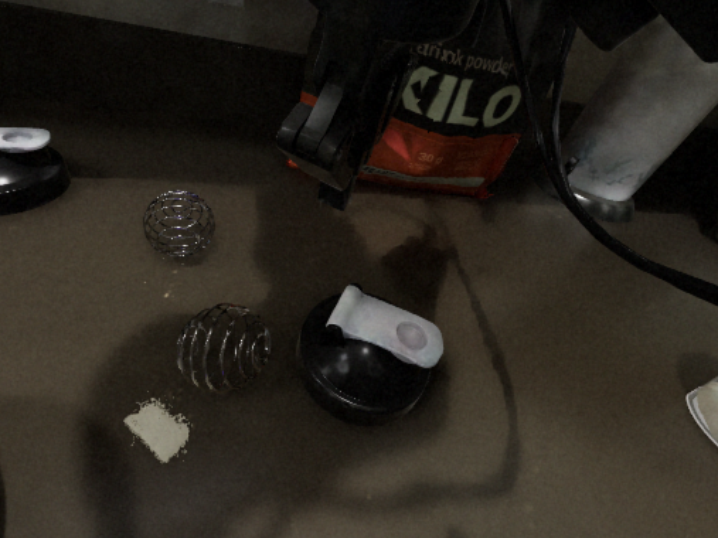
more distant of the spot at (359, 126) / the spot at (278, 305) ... spot at (278, 305)
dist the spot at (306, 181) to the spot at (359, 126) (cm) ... 25.5
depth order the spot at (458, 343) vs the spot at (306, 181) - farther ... spot at (306, 181)
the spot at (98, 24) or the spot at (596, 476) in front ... spot at (596, 476)
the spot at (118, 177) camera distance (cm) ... 32.4
